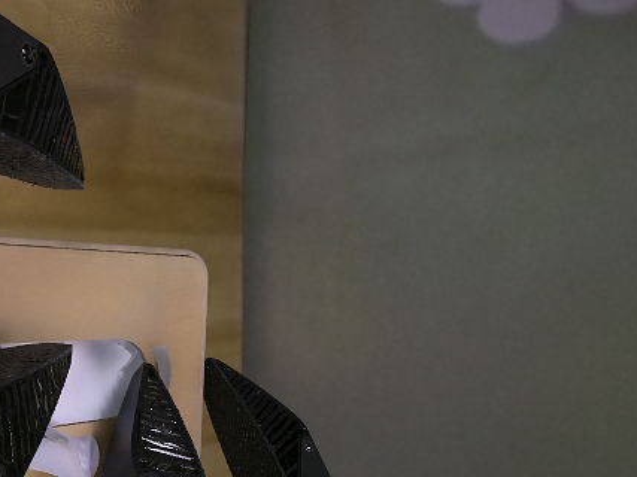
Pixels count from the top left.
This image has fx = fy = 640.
point (297,374) camera depth ... 51.7 centimeters
point (109,269) distance from viewpoint ... 24.9 centimeters
depth reading for point (436,63) ... 41.3 centimeters
camera-nearest of point (573,306) and point (88,254) ... point (88,254)
